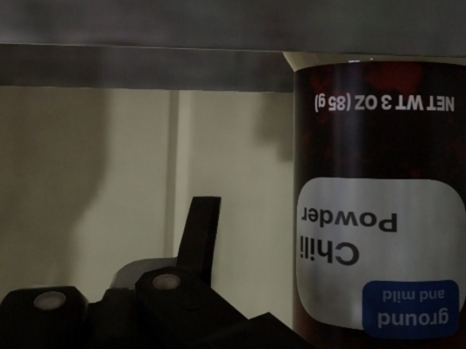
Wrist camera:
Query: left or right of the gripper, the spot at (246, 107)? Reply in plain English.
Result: In the photo, the spot at (246, 107) is found to the left of the gripper.
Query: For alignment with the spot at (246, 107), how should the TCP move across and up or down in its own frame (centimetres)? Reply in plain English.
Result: The in-plane displacement from the gripper axis to the spot at (246, 107) amounts to 3.3 cm to the left and 1.8 cm up.
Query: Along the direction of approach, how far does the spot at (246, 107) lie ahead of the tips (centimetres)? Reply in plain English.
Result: Projected onto the approach axis, the distance from the fingertips to the spot at (246, 107) comes to 4.8 cm.
